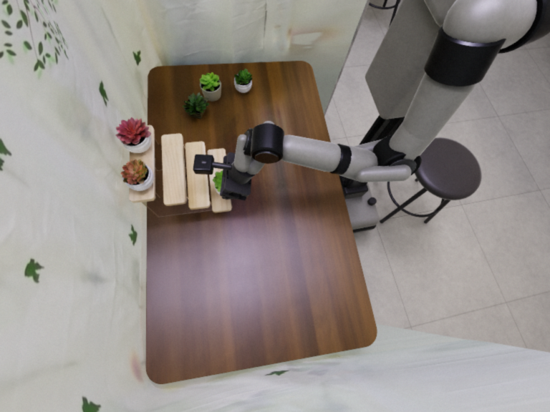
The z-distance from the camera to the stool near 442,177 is 123.0 cm.
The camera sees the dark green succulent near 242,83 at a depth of 91.0 cm.
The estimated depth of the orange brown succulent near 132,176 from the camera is 56.5 cm.
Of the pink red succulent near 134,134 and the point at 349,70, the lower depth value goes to the pink red succulent near 134,134.
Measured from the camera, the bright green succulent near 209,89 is 89.7 cm away.
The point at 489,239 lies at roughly 165.5 cm from the camera.
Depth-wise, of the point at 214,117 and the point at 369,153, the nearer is the point at 369,153.
